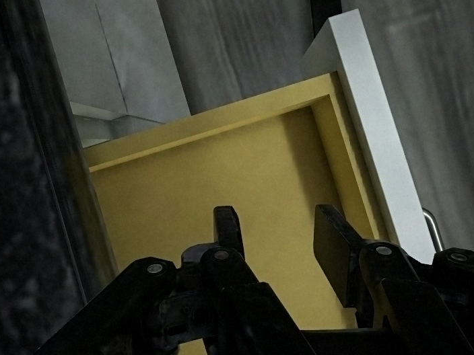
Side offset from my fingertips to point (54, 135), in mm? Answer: Left: 104mm.
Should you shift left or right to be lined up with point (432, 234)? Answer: Right.
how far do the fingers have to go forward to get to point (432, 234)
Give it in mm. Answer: 135mm.
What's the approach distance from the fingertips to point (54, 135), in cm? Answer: 6.9cm.
